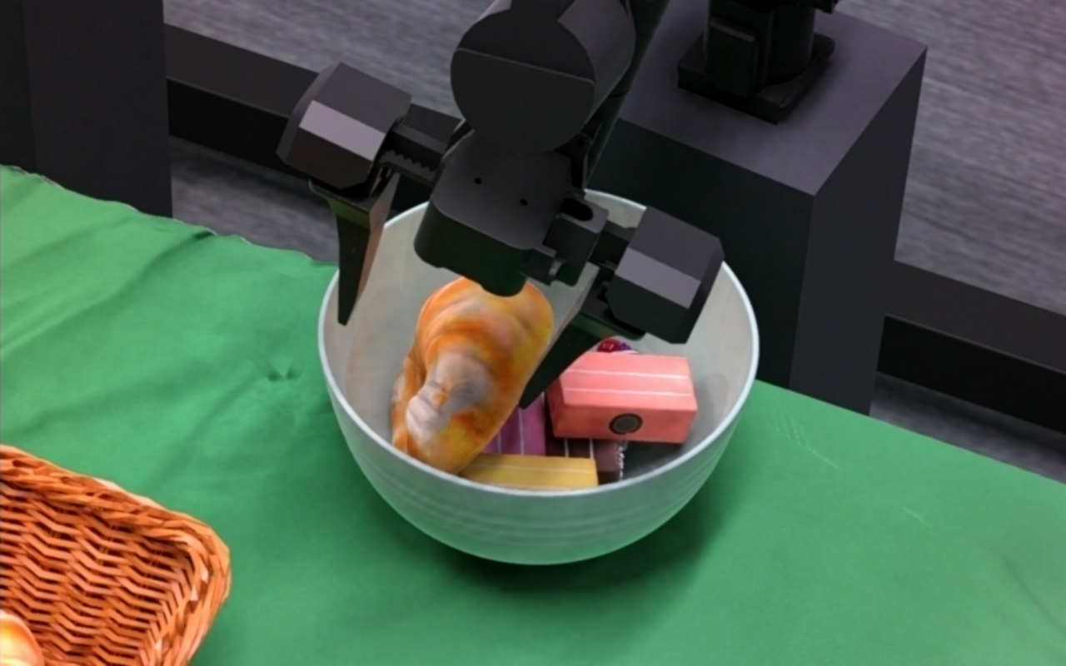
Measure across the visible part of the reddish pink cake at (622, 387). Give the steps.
Actual size ≈ 4.7 cm
Opposite edges: (620, 439), (624, 342)
Size in the image = sqrt((624 - 620)^2 + (439 - 342)^2) = 97 px
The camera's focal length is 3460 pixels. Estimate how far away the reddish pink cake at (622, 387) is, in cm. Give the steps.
Distance = focal length * actual size / size in the image = 3460 * 4.7 / 97 = 167.6 cm
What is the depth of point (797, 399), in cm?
167.2
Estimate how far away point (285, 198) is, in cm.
278.2
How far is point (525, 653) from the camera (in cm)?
154.9
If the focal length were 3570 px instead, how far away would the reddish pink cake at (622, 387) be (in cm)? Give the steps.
Distance = focal length * actual size / size in the image = 3570 * 4.7 / 97 = 173.0 cm
